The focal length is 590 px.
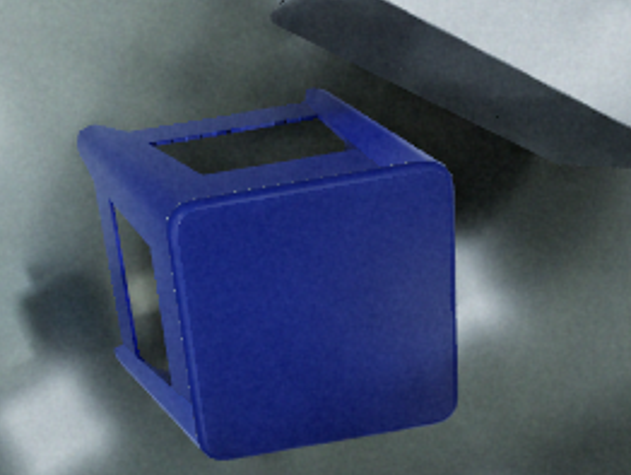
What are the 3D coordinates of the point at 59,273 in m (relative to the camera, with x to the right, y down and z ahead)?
(-0.401, 0.055, 0.856)

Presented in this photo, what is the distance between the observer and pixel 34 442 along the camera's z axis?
2.898ft

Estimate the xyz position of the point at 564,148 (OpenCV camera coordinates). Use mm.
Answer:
(303, -111, 942)

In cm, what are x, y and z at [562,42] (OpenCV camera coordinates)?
(22.8, -19.3, 73.1)

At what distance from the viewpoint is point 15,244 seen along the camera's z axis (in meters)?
0.825

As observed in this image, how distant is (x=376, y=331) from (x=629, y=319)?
82.4cm

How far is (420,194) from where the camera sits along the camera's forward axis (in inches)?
20.46

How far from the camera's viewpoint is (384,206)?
1.677 feet

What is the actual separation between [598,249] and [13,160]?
96.0 centimetres

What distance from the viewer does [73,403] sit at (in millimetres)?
897

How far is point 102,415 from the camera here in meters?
0.917

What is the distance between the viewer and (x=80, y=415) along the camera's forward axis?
904 mm

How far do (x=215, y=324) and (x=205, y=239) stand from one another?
2.79 inches

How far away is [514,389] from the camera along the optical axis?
1.167 metres

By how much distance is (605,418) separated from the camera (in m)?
1.240
